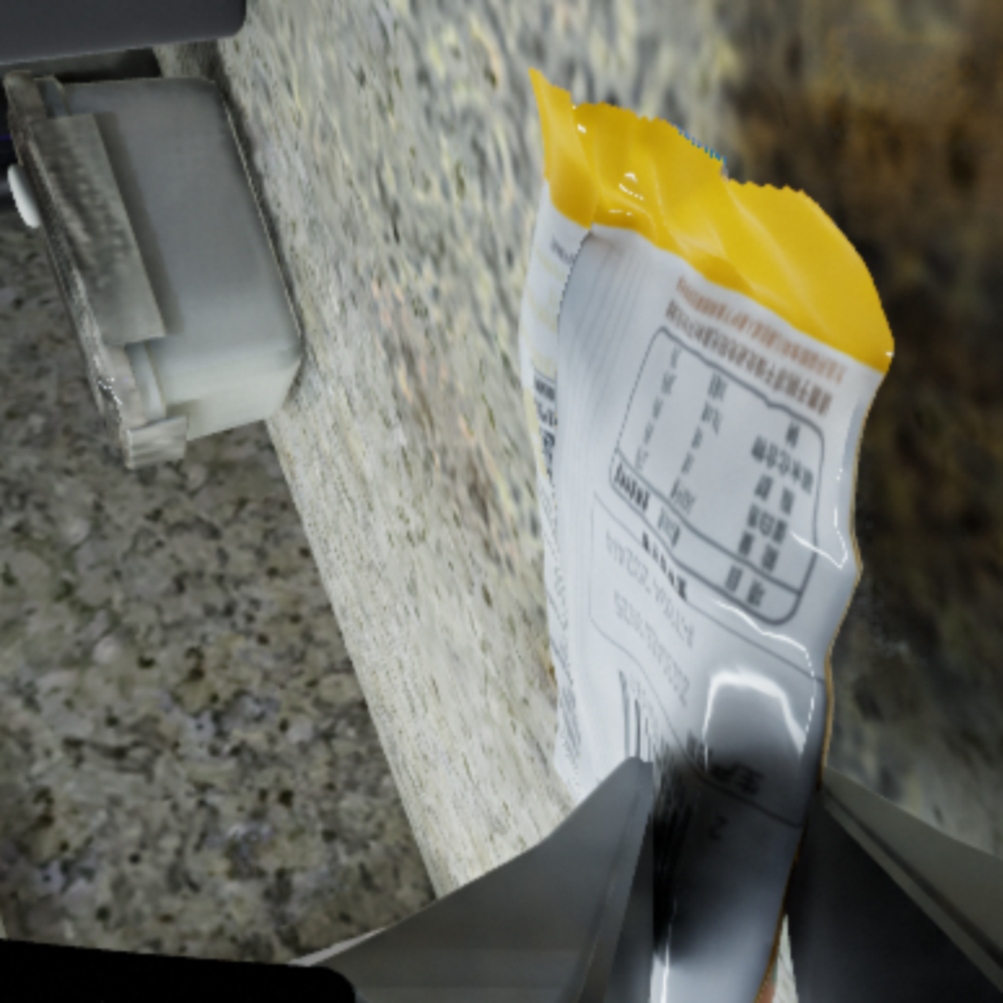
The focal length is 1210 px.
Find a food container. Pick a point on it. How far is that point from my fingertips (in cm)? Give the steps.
Where the fingertips would meet: pixel (711, 790), depth ~ 11.9 cm
Food container: pixel (206, 276), depth ~ 41.8 cm
Ahead = object depth - fingertip depth = 41.8 - 11.9 = 29.9 cm
Right of the fingertips ~ -16.0 cm
Down from the fingertips ~ -13.5 cm
Straight-line distance = sqrt(ahead**2 + right**2 + down**2) = sqrt(29.9**2 + (-16.0)**2 + (-13.5)**2) = 36.5 cm
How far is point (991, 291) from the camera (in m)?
0.120
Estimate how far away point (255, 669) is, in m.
0.556
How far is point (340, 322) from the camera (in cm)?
37.7
